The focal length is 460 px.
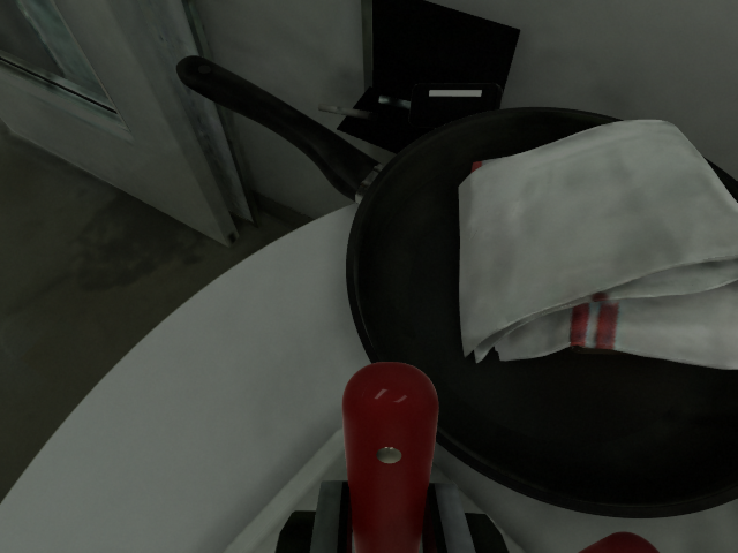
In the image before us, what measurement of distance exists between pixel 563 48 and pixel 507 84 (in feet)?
0.272

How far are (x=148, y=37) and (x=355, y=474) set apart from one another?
2.933ft

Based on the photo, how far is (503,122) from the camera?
1.296ft

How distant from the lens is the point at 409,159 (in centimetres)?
37.4

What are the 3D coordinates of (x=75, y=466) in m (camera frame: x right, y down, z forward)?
(-0.196, 0.127, 0.308)

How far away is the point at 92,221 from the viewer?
4.336 ft

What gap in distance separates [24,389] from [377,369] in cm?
130.5

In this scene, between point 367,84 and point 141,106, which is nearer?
point 367,84

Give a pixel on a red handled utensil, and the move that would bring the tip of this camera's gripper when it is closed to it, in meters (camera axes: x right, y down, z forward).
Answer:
(381, 433), offset (-0.002, -0.026, -0.021)

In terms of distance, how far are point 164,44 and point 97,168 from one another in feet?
1.975

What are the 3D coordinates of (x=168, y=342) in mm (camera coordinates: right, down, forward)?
(-153, 51, 352)

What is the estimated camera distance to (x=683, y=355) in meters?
0.254

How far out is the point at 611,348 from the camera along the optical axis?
265 mm

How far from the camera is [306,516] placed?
3.62 inches

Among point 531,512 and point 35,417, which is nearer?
point 531,512

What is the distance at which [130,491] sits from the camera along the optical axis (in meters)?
0.300

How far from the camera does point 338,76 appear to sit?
754 mm

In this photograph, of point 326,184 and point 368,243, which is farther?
point 326,184

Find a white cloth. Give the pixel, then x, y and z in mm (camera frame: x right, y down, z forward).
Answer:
(630,207), at (165, -43, 291)
